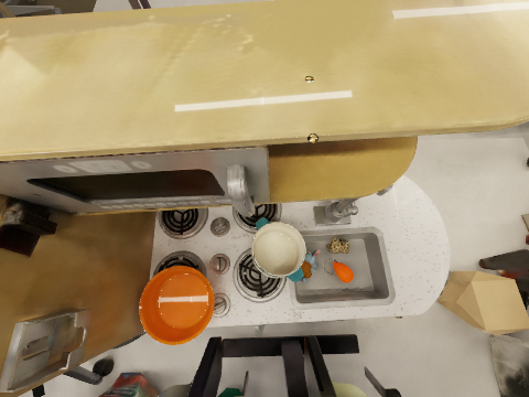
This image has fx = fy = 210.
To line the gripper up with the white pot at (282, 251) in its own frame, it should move 4.2cm to the right and 6.0cm down.
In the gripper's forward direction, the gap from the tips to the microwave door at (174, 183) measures 14.4cm.
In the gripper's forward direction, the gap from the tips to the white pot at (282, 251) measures 41.4cm.
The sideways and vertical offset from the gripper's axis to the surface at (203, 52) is 5.7cm to the left and 21.9cm up.
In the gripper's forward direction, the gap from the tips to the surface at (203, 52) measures 8.4cm.
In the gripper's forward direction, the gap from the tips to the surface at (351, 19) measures 9.2cm.
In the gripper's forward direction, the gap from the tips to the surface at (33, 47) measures 9.2cm.
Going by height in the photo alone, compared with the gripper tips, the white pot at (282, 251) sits higher.
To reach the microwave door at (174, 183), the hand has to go left.
